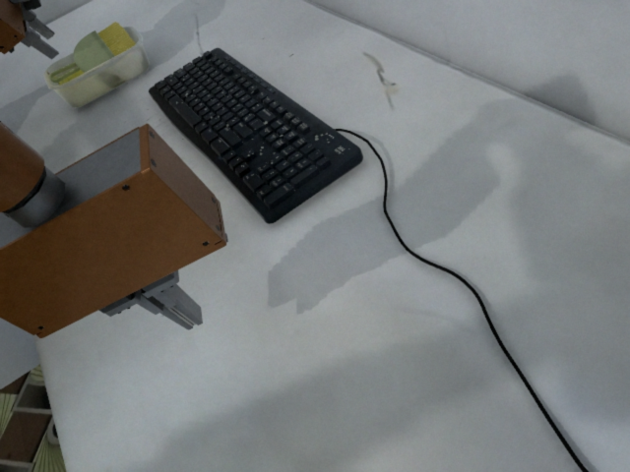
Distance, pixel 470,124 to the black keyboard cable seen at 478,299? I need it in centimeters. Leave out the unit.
25.6
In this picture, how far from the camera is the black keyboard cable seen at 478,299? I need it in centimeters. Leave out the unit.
49.8
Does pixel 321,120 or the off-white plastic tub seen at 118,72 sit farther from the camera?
off-white plastic tub seen at 118,72
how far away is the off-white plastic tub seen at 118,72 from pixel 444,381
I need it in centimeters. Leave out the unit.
81.0
